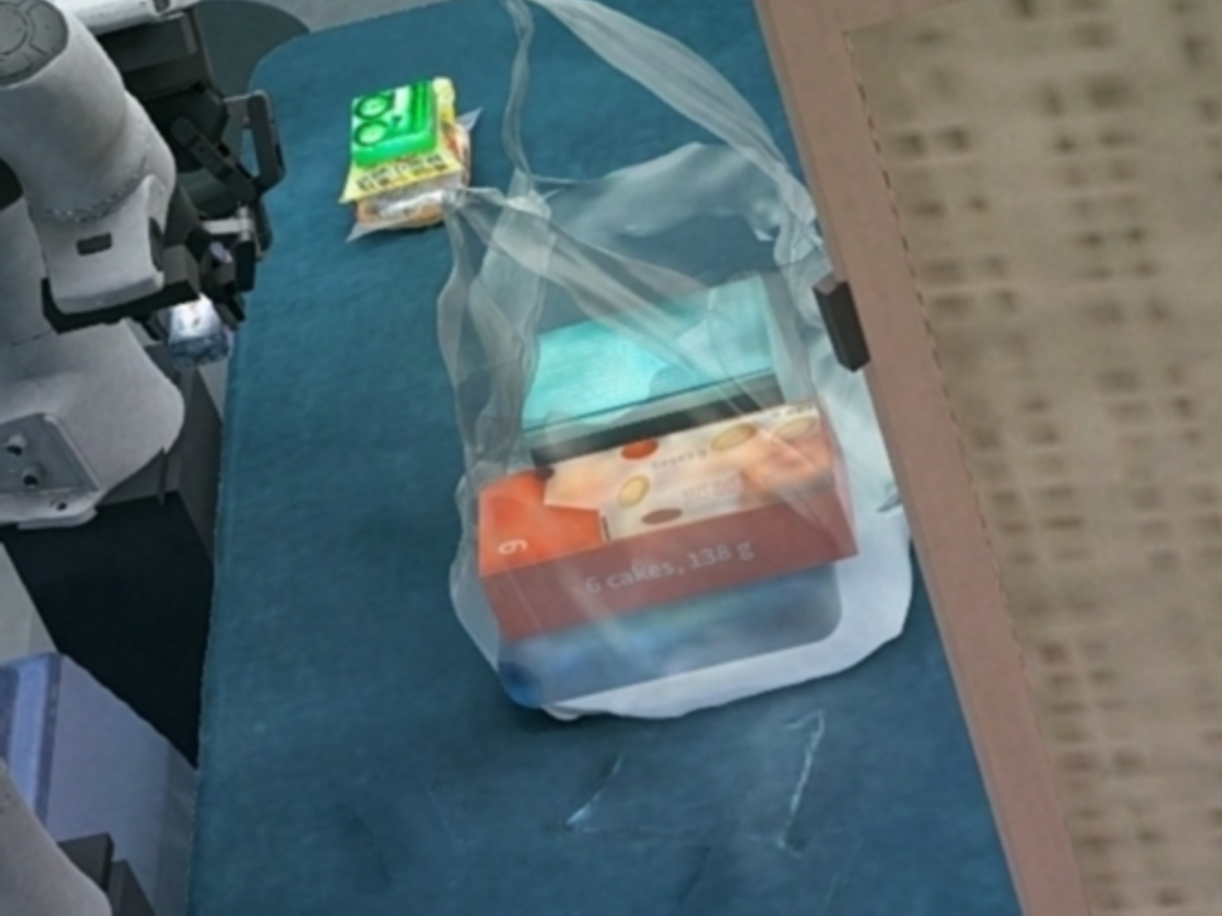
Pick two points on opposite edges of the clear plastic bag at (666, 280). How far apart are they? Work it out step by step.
True size ≈ 44.3 cm
Edges: (654, 31), (688, 712)
Size in the image = √((688 - 654)² + (712 - 31)²) = 682 px
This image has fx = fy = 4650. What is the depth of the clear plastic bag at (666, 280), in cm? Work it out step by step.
Depth = focal length · true size / size in the image = 4650 · 44.3 / 682 = 302.0 cm
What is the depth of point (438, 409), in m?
3.329
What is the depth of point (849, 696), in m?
3.002
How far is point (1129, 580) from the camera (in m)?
2.137
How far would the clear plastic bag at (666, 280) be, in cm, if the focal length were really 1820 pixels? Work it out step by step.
Depth = focal length · true size / size in the image = 1820 · 44.3 / 682 = 118.2 cm
